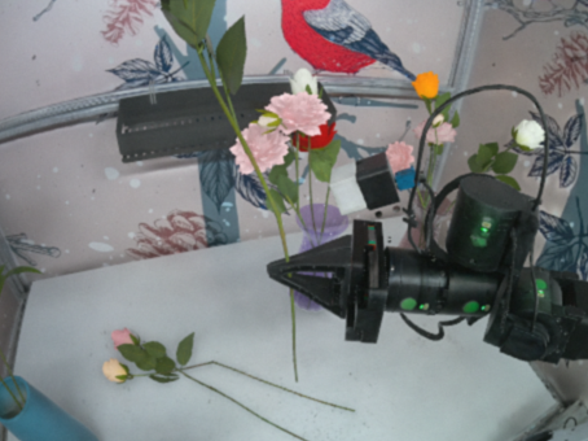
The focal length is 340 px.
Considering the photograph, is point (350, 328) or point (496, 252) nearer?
point (496, 252)

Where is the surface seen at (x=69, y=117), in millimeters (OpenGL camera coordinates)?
(-429, 206, -545)

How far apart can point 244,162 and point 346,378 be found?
0.42m

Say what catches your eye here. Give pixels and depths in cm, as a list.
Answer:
- white rose [530, 130]: 48.1 cm
- blue opaque vase [36, 415]: 29.8 cm
- black hanging basket [205, 99]: 61.8 cm

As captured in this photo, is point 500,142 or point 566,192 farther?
point 500,142

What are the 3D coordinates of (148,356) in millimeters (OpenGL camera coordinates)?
(-279, -248, -574)

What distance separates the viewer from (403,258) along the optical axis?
0.905 ft

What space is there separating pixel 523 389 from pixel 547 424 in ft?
0.32

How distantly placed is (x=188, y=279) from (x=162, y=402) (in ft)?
1.01

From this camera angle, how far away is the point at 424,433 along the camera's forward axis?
49.0 centimetres

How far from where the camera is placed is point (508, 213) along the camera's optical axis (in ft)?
0.70

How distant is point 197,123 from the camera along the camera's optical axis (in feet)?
1.76

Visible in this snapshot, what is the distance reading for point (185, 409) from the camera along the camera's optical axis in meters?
0.51

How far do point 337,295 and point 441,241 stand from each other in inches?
31.66

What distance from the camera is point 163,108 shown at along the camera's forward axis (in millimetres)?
599

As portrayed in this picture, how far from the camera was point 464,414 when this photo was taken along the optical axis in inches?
20.30

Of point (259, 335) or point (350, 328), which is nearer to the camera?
point (350, 328)

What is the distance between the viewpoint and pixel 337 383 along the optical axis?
57.6 centimetres
